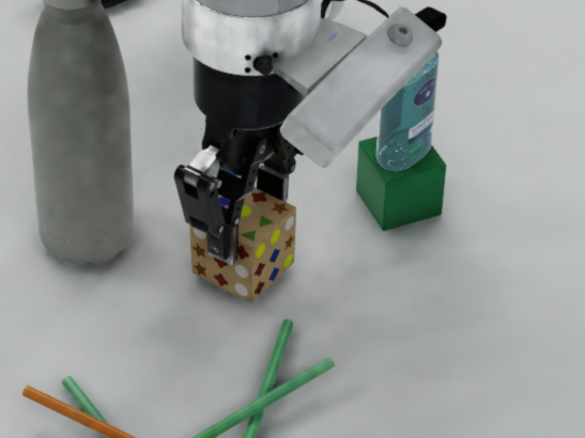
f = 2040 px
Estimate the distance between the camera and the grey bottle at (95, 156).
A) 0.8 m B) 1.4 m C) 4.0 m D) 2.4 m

B

